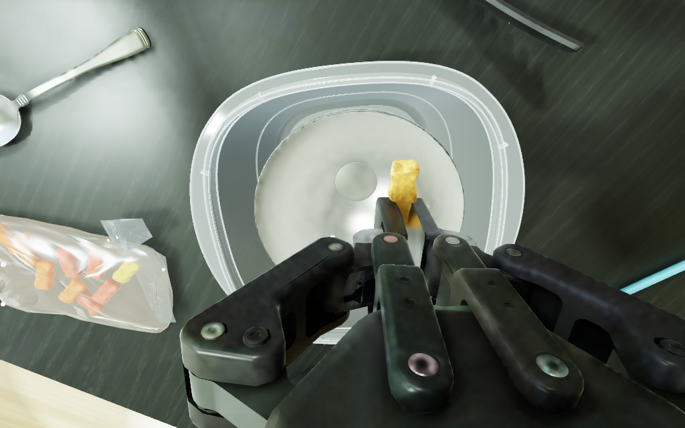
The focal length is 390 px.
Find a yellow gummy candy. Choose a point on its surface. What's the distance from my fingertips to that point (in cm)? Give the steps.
Where the fingertips would meet: at (398, 220), depth ≈ 17.4 cm
Yellow gummy candy: at (406, 186), depth ≈ 15.8 cm
Ahead = object depth - fingertip depth = 15.8 - 17.4 = -1.6 cm
Right of the fingertips ≈ 0.1 cm
Down from the fingertips ≈ -1.4 cm
Straight-line distance = √(ahead² + right² + down²) = √((-1.6)² + 0.1² + (-1.4)²) = 2.1 cm
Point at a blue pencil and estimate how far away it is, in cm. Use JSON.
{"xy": [675, 270], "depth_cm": 30.6}
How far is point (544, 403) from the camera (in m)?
0.072
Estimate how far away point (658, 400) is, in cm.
7.7
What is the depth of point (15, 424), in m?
1.439
